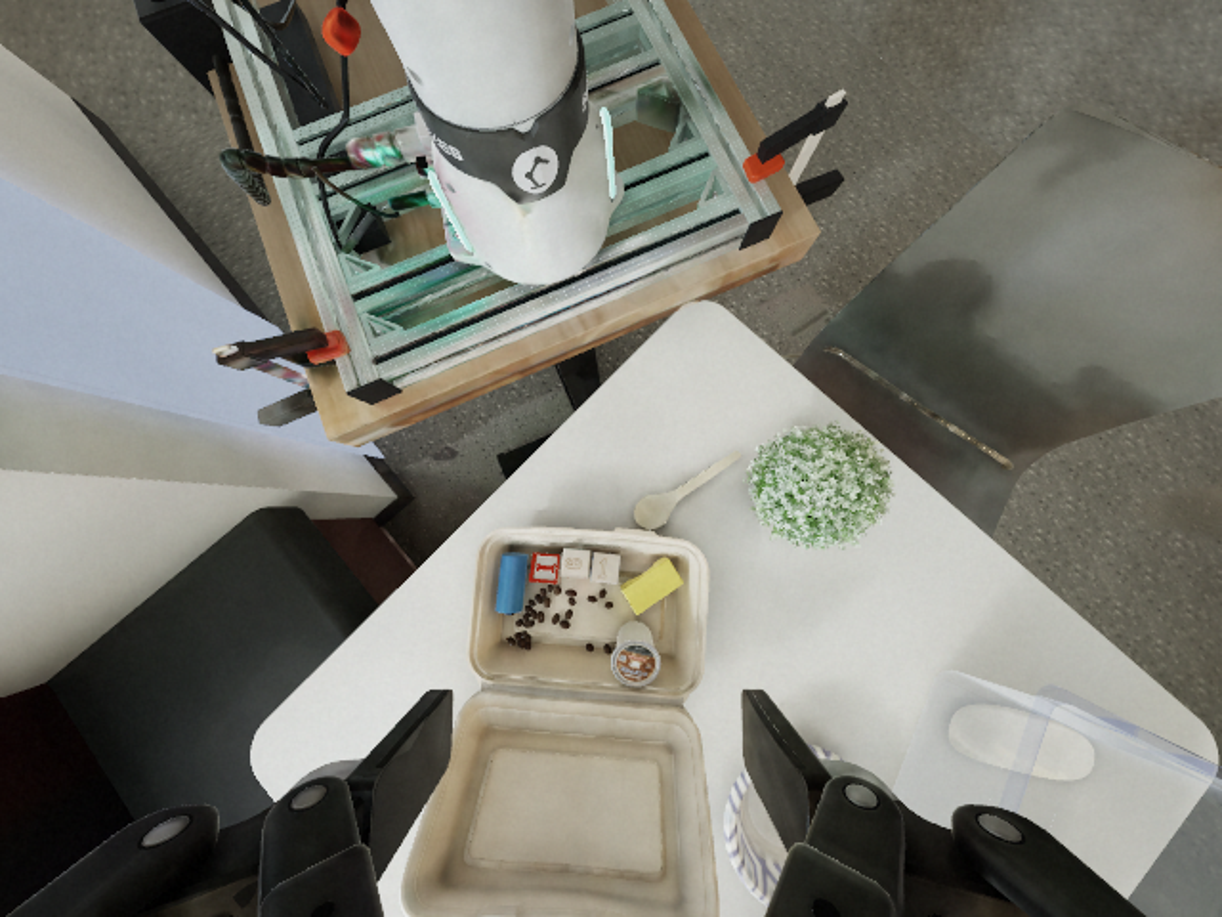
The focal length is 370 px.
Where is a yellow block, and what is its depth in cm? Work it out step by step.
Position in the image: (657, 589)
Opposite edges: (628, 601), (674, 569)
Size in the image = sqrt((674 - 628)**2 + (601 - 569)**2) = 56 px
Real size ~ 5.8 cm
Distance = focal length * real size / size in the image = 370 * 5.8 / 56 = 38.3 cm
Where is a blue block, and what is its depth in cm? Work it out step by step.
Position in the image: (512, 572)
Opposite edges: (508, 612), (514, 552)
Size in the image = sqrt((514 - 508)**2 + (612 - 552)**2) = 60 px
Real size ~ 6.3 cm
Distance = focal length * real size / size in the image = 370 * 6.3 / 60 = 38.9 cm
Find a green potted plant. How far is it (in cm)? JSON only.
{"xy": [820, 499], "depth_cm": 31.5}
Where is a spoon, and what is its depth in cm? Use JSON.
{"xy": [657, 514], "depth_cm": 43.2}
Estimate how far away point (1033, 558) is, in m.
1.116
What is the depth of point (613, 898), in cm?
28.1
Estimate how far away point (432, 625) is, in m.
0.423
